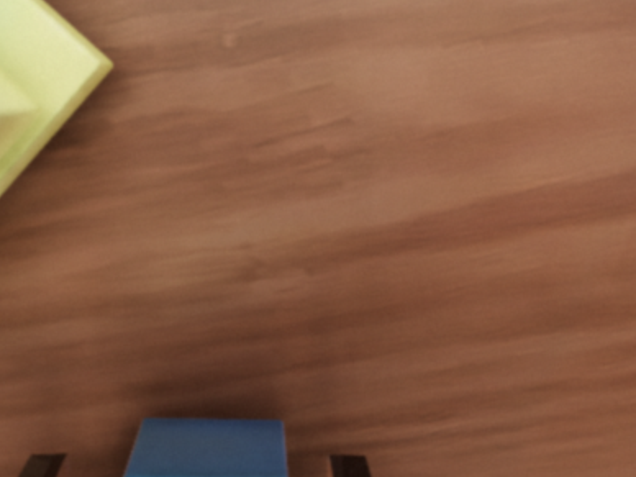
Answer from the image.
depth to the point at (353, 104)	6.8 in
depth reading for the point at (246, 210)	6.9 in
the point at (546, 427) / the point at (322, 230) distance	2.4 in
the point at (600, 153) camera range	7.0 in
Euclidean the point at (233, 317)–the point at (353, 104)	1.9 in
